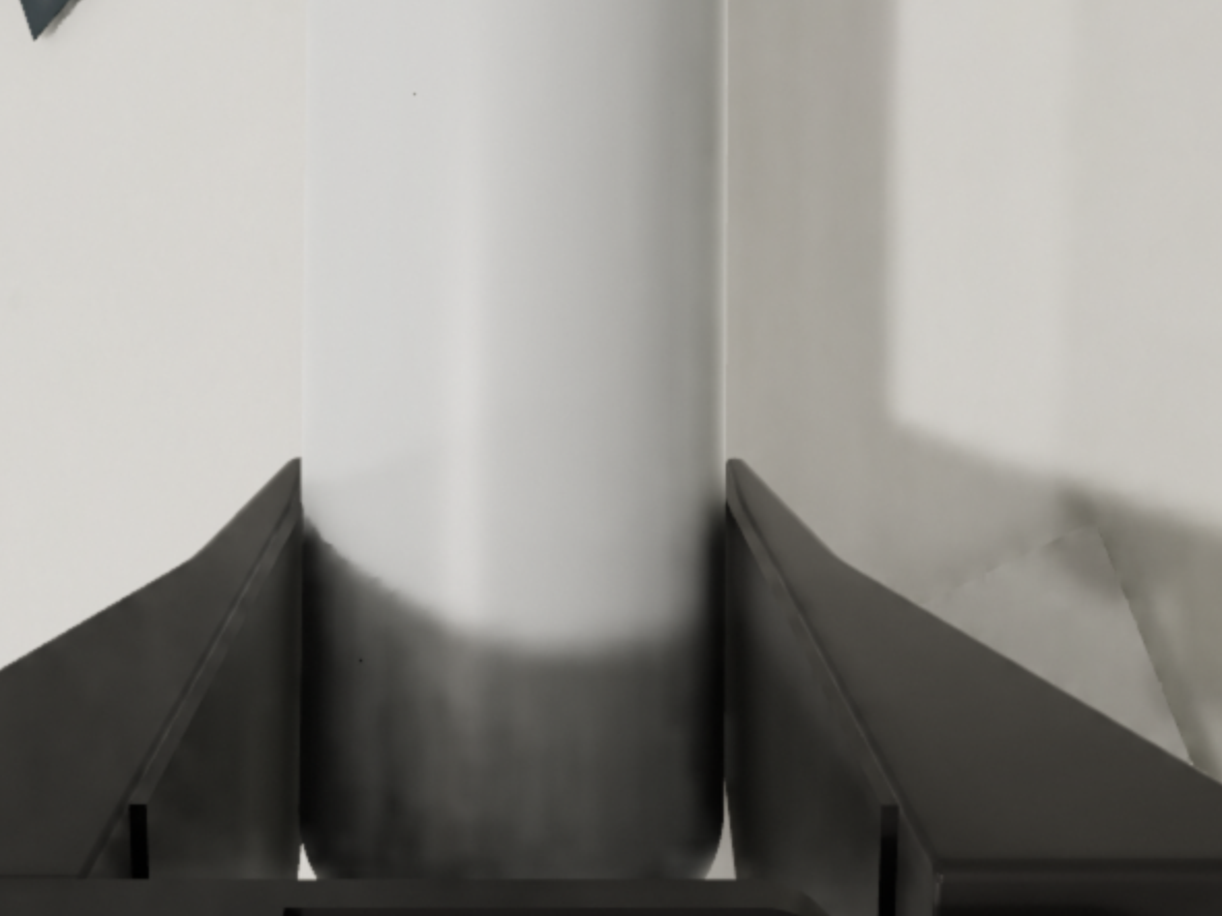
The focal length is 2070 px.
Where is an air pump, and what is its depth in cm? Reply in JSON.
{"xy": [551, 336], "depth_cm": 16.1}
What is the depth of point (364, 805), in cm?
16.3
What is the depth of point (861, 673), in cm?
13.7
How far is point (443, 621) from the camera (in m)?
0.160
